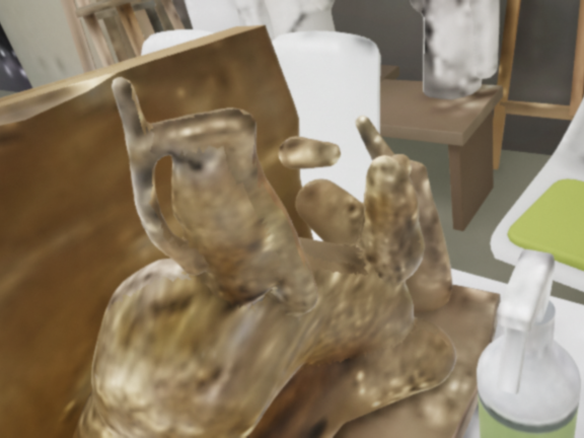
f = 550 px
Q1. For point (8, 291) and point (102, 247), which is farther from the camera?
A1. Point (102, 247) is more distant.

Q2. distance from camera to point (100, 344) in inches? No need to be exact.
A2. It's roughly 14 in from the lens.

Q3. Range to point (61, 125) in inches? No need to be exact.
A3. 14 in or so.

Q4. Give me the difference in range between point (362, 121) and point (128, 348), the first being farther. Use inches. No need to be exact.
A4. It's 9 in farther away.

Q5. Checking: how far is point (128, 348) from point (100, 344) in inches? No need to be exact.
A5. About 1 in, straight-line.

